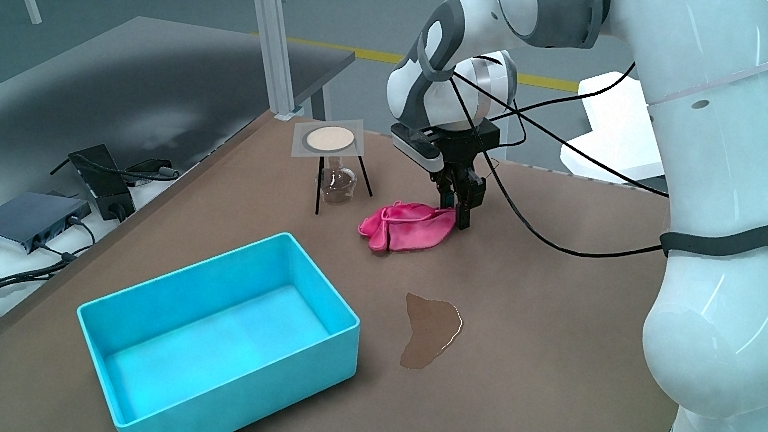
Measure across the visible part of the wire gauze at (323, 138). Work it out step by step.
True size: about 12.5 cm
Edge pixels: (293, 139), (362, 137)
Size in the image = sqrt((362 - 293)^2 + (139 - 137)^2) = 69 px
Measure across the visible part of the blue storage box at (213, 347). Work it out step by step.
True size: about 33.7 cm
Edge pixels: (102, 387), (344, 301)
Size in the image = sqrt((344 - 102)^2 + (387 - 301)^2) = 257 px
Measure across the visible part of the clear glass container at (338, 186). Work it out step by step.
True size: about 6.8 cm
Edge pixels: (338, 169), (338, 205)
Size in the image = 205 - 169 = 36 px
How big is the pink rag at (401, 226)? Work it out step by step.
True size: about 16.4 cm
Edge pixels: (358, 226), (453, 226)
Size in the image = 453 - 358 = 95 px
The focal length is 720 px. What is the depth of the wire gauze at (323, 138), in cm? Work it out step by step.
Distance = focal length * true size / size in the image = 720 * 12.5 / 69 = 130.4 cm
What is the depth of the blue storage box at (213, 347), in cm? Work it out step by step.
Distance = focal length * true size / size in the image = 720 * 33.7 / 257 = 94.4 cm
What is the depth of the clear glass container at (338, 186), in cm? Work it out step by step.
Distance = focal length * true size / size in the image = 720 * 6.8 / 36 = 136.0 cm
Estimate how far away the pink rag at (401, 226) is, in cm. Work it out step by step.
Distance = focal length * true size / size in the image = 720 * 16.4 / 95 = 124.3 cm
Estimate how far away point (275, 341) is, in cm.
104.2
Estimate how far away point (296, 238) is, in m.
1.246
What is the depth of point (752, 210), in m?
0.523
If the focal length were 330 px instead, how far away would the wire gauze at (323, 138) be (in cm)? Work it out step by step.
Distance = focal length * true size / size in the image = 330 * 12.5 / 69 = 59.8 cm
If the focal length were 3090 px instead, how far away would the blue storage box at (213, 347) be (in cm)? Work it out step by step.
Distance = focal length * true size / size in the image = 3090 * 33.7 / 257 = 405.2 cm
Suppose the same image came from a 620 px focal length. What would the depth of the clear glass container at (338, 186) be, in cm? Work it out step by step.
Distance = focal length * true size / size in the image = 620 * 6.8 / 36 = 117.1 cm
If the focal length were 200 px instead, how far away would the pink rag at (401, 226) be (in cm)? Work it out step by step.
Distance = focal length * true size / size in the image = 200 * 16.4 / 95 = 34.5 cm
